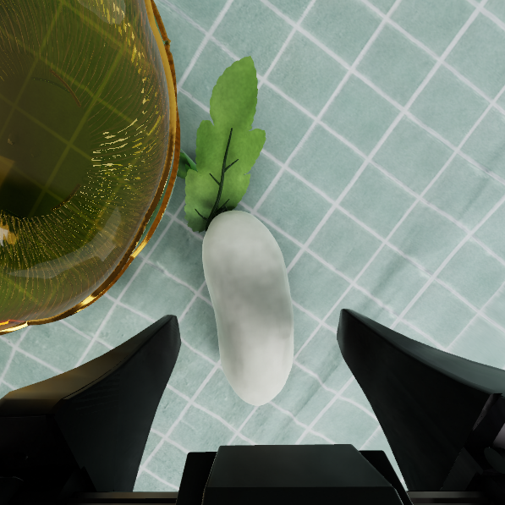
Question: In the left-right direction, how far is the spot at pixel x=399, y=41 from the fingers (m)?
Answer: Just about 0.097m to the right.

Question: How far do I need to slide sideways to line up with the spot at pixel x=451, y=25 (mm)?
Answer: Roughly 131mm to the right for the spot at pixel x=451, y=25.

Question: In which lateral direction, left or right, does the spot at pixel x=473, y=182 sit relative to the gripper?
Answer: Right, no doubt.

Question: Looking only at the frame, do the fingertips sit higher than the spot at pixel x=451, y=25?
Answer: No.

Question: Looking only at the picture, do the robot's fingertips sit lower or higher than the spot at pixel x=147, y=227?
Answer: The robot's fingertips are lower in the picture.

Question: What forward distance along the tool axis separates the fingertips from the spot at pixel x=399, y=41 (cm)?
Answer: 8.4cm or so.

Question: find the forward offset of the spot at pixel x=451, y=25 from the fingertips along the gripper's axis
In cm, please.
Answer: Close to 8.6cm.

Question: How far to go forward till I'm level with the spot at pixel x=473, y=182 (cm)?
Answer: That'd be 5.7cm.

